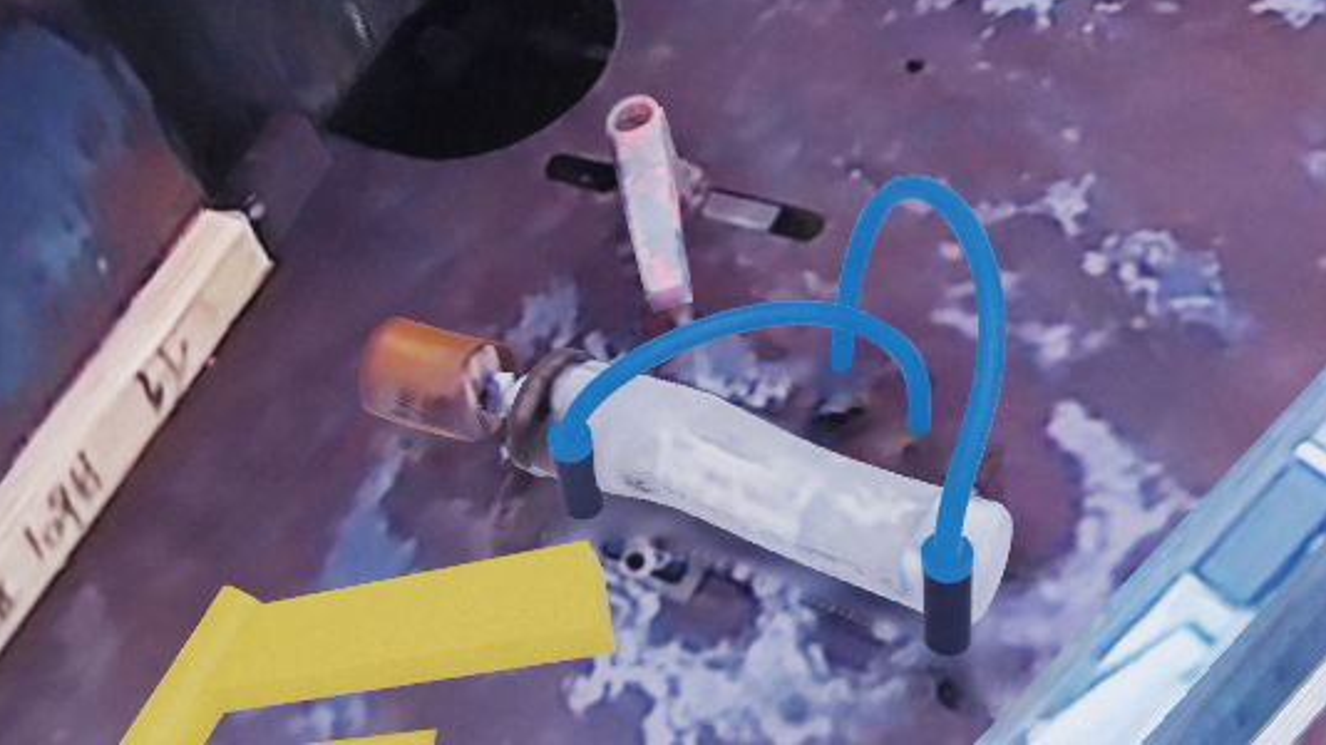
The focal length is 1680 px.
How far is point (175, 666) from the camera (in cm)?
45.3
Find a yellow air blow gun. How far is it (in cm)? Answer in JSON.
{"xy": [545, 599], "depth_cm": 43.2}
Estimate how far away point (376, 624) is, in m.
0.443
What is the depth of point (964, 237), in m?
0.376
